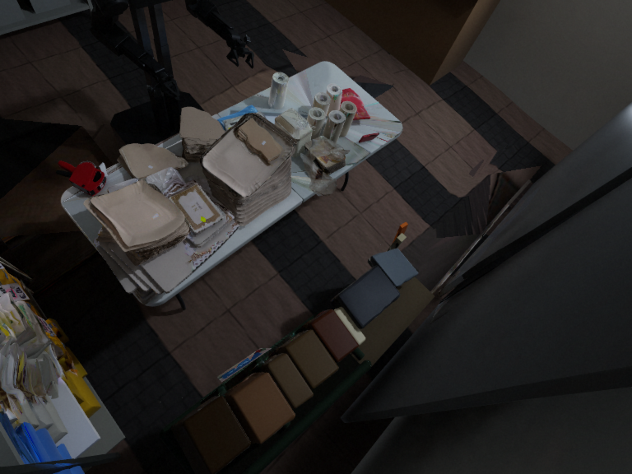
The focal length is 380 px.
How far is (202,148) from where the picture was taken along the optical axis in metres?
1.955

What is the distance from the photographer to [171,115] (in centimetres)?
252.1

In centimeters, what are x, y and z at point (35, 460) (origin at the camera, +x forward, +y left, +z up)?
(122.3, 90.9, -72.5)

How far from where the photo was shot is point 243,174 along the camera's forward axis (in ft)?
5.538

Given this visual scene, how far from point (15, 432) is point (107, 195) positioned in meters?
0.826

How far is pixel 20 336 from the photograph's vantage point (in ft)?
4.654

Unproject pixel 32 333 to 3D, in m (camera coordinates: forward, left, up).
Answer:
(1.439, 1.083, -0.369)

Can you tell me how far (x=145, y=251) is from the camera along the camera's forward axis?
1378mm

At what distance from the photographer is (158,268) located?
154.0cm

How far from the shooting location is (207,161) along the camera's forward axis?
5.507ft

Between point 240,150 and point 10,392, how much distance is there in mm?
1273

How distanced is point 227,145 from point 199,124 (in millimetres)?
370

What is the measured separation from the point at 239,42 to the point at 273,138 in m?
0.730

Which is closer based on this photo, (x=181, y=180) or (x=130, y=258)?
(x=130, y=258)

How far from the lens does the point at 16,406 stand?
1318mm

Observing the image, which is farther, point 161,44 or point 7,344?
point 161,44

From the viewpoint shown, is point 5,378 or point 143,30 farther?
point 143,30
